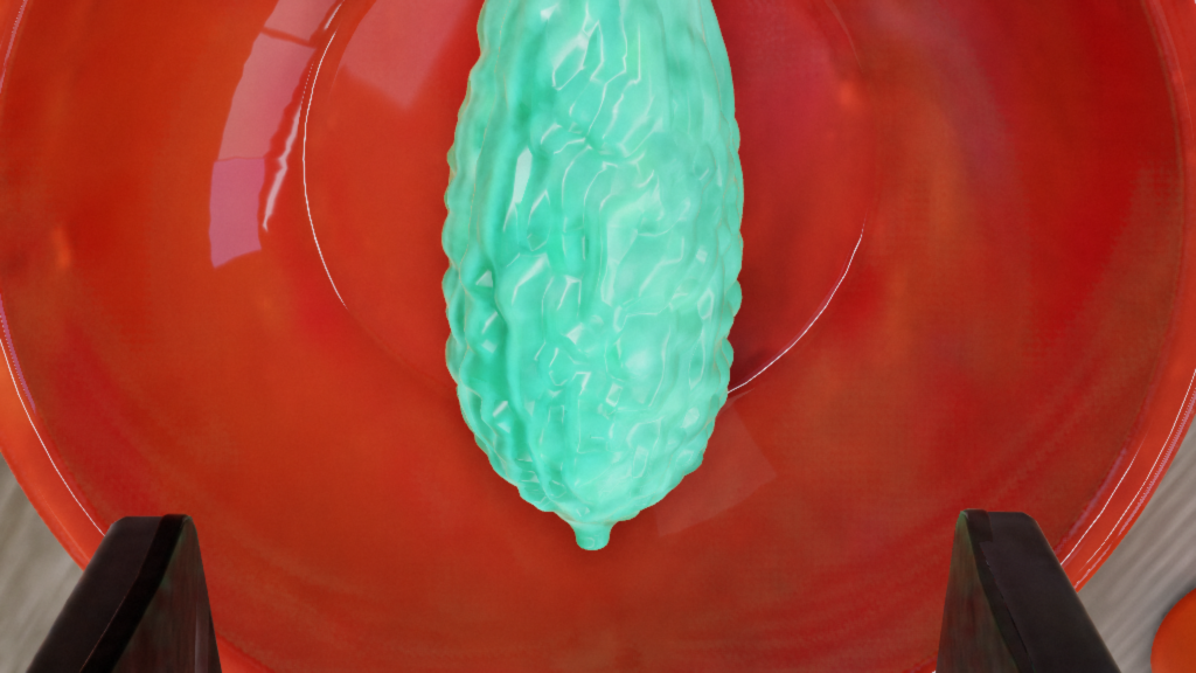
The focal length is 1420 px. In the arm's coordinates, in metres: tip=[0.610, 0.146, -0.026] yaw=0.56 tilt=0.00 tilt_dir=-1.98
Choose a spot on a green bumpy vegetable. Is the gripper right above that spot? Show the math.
Green bumpy vegetable: at (570, 143)
Going straight down, the gripper lands at: (588, 301)
Offset right in the image ≈ -0.003 m
Offset up in the image ≈ 0.020 m
Image right, in the arm's axes = (cos(yaw), sin(yaw)) = (cos(0.56), sin(0.56)) = (0.847, 0.531)
Image up, in the arm's axes = (-sin(yaw), cos(yaw)) = (-0.531, 0.847)
Move = offset right · image right + offset up · image up = -0.003 · (0.847, 0.531) + 0.020 · (-0.531, 0.847) = (-0.013, 0.015) m
New position = tip + move = (0.610, 0.146) + (-0.013, 0.015) = (0.597, 0.161) m
Distance to move = √((-0.013)² + 0.015²) = 0.01985 m
Lined up (within 0.02 m)? 0.01985 < 0.02, so yes
